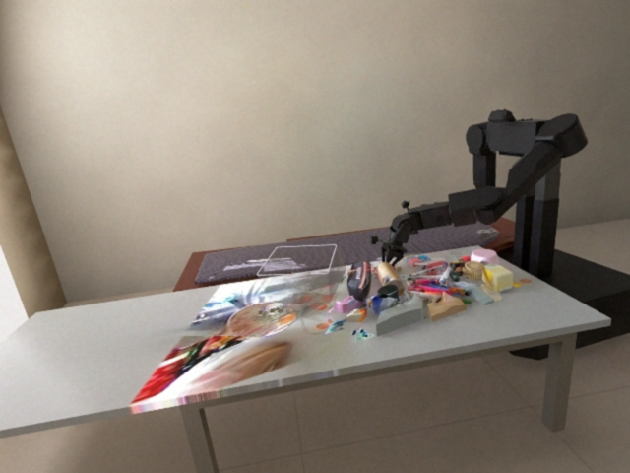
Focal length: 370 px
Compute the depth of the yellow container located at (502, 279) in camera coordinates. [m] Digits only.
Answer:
1.20
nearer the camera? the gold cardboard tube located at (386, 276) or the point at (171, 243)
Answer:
gold cardboard tube located at (386, 276)
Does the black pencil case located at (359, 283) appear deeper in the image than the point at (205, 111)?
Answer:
no
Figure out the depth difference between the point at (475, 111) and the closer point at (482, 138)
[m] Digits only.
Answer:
0.93
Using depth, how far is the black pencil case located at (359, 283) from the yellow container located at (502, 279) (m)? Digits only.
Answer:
0.46
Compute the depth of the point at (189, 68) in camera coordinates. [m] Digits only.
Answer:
2.22
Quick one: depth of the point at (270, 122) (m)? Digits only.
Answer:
2.37
